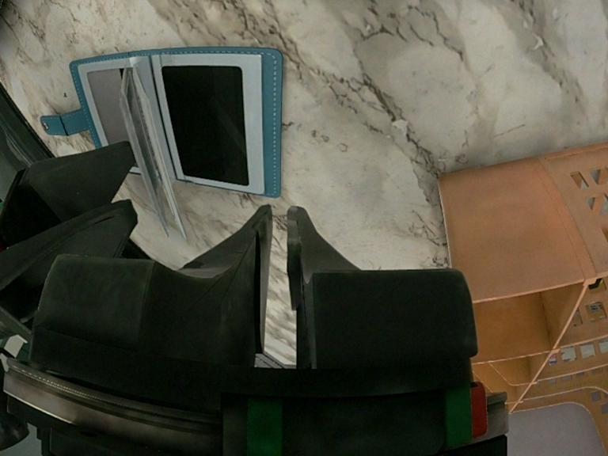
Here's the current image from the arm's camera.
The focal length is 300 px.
the blue card holder at x=265, y=71 camera distance	144 millimeters
the point at x=192, y=343 depth value	48 millimeters
farther of the point at x=420, y=264 and the point at x=3, y=337	the point at x=420, y=264
the point at x=93, y=18 depth value	129 millimeters
viewer distance to the point at x=457, y=126	144 millimeters
the point at x=386, y=157 camera distance	171 millimeters
